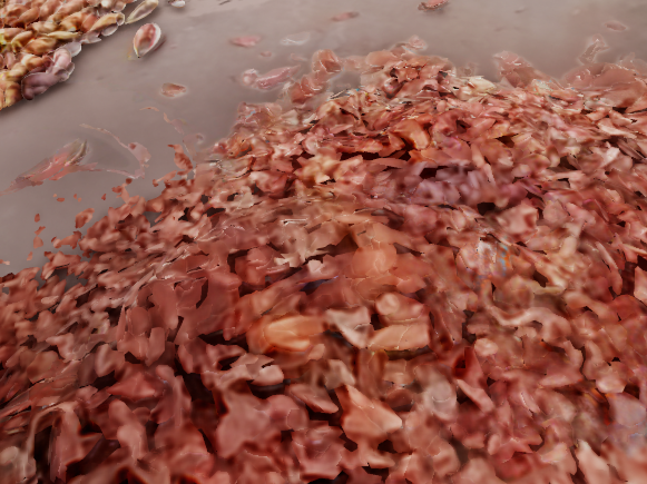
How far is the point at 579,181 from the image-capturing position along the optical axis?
0.972ft

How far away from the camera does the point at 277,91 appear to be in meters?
0.384

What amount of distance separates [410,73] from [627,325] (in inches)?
8.44

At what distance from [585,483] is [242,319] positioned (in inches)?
6.28

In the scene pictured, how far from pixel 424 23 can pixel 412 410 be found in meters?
0.310

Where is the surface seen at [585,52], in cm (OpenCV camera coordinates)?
(18.8, -13.7, 38.1)

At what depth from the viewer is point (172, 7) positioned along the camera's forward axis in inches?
18.10

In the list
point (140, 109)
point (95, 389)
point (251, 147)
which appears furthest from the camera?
point (140, 109)

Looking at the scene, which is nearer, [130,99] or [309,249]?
[309,249]

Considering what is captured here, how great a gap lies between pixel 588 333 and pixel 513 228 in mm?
63

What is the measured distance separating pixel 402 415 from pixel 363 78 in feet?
0.805

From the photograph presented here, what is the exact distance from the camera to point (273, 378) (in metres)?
0.228

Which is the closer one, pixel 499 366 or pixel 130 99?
pixel 499 366

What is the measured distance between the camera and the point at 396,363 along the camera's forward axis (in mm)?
251

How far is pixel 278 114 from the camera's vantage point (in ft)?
1.210

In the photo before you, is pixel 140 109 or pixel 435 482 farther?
pixel 140 109

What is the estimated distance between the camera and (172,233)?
0.310 m

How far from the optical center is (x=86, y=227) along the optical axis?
324 mm

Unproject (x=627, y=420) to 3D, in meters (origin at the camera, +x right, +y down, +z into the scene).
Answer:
(0.127, 0.075, 0.230)

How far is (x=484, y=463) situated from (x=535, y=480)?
20mm

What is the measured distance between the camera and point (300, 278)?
0.247 meters

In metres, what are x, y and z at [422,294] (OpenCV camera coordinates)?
(0.049, 0.026, 0.261)

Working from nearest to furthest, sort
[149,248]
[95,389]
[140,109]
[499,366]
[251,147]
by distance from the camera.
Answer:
1. [95,389]
2. [499,366]
3. [149,248]
4. [251,147]
5. [140,109]
